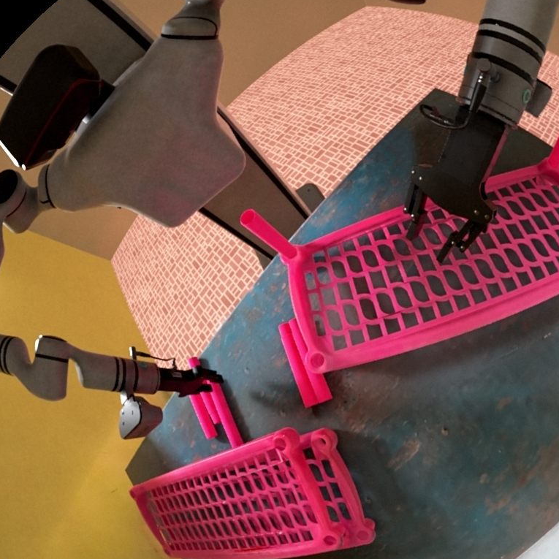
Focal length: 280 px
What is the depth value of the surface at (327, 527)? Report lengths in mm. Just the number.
323

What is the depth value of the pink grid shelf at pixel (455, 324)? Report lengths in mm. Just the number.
352

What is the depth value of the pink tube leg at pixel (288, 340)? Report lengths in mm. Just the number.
522

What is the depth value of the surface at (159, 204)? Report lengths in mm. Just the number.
435

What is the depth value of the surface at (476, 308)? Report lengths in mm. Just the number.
337

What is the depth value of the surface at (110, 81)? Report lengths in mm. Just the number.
351

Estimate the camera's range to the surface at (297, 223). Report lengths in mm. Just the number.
928

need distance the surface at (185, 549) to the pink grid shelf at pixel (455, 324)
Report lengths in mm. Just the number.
865

